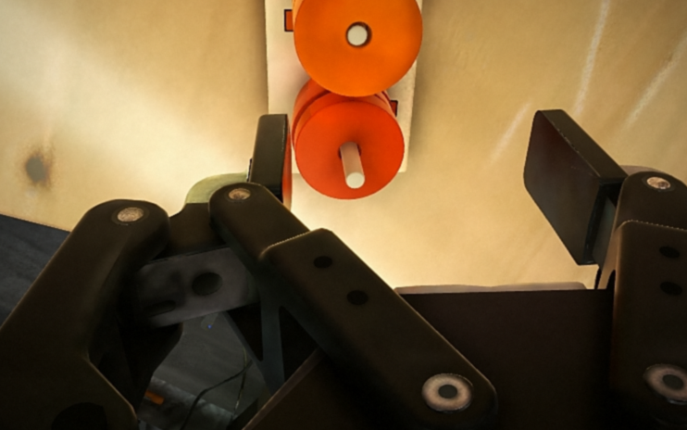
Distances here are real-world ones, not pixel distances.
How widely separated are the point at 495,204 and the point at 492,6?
86mm

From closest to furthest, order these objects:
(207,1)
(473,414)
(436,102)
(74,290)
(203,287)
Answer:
(473,414), (74,290), (203,287), (207,1), (436,102)

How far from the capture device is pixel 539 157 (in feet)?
0.50

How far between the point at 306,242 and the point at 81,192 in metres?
0.19

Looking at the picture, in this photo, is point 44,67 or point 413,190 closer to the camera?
point 44,67

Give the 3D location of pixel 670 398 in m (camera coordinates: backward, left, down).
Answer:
(-0.065, -0.035, 0.019)

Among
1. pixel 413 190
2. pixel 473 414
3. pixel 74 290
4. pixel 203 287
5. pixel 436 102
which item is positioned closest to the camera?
pixel 473 414

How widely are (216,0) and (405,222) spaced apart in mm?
121

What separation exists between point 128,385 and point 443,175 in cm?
18.8

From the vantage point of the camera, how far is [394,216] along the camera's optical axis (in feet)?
0.89

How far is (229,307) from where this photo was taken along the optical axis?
115 mm

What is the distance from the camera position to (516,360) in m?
0.08

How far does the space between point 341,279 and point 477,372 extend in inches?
0.88

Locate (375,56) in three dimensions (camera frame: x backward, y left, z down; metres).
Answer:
(-0.178, -0.009, -0.046)

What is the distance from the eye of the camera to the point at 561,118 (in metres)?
0.15

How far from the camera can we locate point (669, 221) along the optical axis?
0.339 feet

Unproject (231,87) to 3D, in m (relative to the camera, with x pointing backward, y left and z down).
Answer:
(-0.234, 0.043, -0.048)

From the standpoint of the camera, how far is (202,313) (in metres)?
0.11

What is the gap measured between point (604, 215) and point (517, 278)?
176 mm

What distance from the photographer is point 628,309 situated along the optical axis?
0.08 m

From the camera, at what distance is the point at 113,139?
0.24 meters

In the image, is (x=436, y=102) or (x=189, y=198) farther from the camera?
(x=436, y=102)
